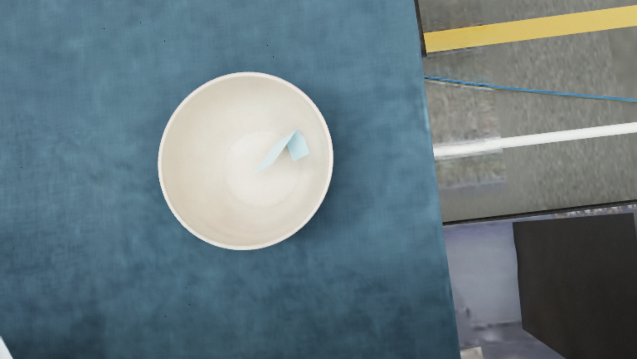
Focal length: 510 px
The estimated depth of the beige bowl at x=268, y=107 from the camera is 37.7 cm.
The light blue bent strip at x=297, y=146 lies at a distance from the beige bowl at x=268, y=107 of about 3.6 cm.
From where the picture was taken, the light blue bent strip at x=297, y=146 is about 38.1 cm away.
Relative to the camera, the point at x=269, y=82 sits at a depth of 34.6 cm.
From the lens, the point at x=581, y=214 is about 71.8 cm away.
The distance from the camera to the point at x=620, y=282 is 38.5 cm.
